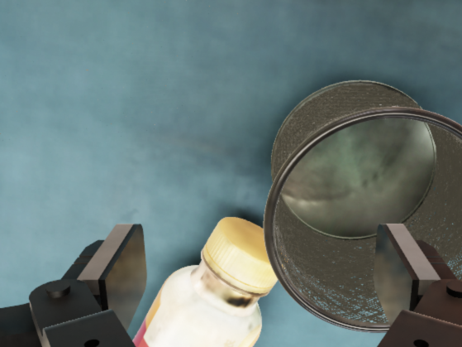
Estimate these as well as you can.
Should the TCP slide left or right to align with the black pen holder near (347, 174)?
right
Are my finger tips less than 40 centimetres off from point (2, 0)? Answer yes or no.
yes
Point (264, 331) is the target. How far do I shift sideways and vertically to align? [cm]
0.2 centimetres to the right, 10.8 centimetres down
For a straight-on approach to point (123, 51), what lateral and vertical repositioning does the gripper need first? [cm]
6.7 centimetres to the left, 5.1 centimetres up
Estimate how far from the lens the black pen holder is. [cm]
approx. 26.7 centimetres
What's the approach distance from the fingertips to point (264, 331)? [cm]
approx. 11.6 centimetres
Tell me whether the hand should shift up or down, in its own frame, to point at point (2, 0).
up
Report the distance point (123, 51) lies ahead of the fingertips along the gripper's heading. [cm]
approx. 11.7 centimetres
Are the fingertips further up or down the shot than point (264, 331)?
up
